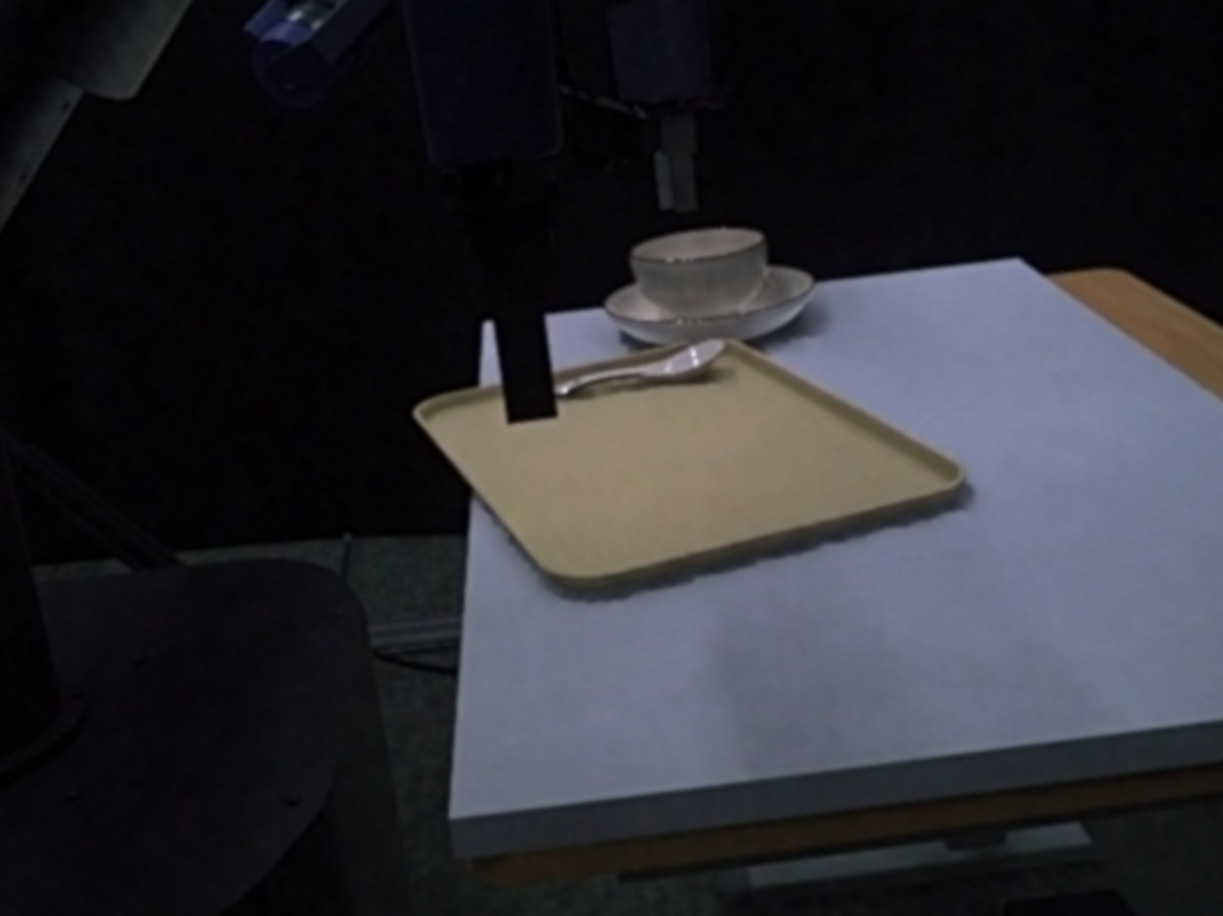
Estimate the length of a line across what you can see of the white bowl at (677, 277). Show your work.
Physical size ≈ 10.7 cm
Edges: (637, 282), (765, 267)
Size in the image = √((765 − 637)² + (282 − 267)²) = 129 px
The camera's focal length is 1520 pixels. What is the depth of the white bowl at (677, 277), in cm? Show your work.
Distance from the camera = focal length × physical size ÷ size in the image = 1520 × 10.7 ÷ 129 = 126.1 cm
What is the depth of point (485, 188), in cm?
49.7
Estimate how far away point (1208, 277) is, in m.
2.296
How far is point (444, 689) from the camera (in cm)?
199.7
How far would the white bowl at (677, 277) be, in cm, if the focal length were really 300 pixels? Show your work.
Distance from the camera = focal length × physical size ÷ size in the image = 300 × 10.7 ÷ 129 = 24.9 cm
